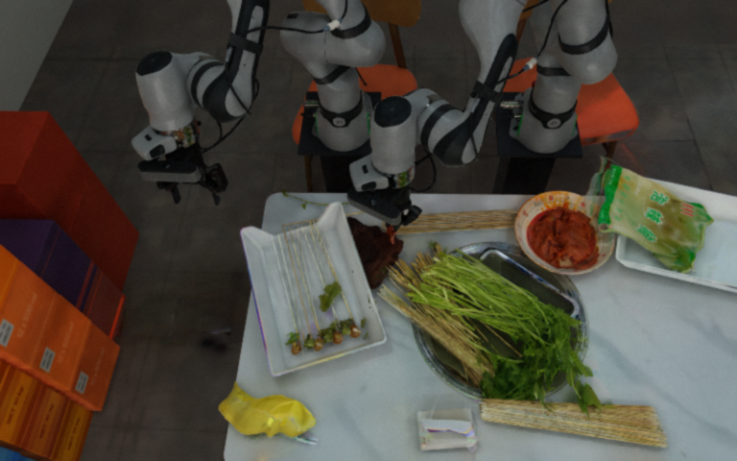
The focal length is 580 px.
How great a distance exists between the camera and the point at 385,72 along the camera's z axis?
221.4 cm

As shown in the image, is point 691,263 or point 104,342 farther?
point 104,342

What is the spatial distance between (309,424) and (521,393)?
0.46 metres

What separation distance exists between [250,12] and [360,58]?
346mm

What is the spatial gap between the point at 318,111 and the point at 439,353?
0.73 metres

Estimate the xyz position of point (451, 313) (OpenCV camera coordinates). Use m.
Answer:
(0.192, 0.192, 1.352)

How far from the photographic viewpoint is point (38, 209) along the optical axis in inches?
69.34

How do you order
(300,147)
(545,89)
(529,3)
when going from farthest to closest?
(529,3), (300,147), (545,89)

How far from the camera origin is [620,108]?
2060 mm

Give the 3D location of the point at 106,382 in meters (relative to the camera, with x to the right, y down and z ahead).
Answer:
(-0.921, 0.536, 2.059)

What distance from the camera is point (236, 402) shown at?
1.26 metres

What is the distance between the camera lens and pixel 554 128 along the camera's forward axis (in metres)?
1.53

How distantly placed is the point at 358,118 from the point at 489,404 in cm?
80.9

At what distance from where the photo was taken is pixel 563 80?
4.663 ft

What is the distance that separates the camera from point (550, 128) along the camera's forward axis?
1.53 metres

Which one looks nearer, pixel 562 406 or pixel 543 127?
pixel 562 406

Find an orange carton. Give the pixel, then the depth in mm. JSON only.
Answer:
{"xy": [55, 360], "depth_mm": 1754}

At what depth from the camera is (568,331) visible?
1299mm
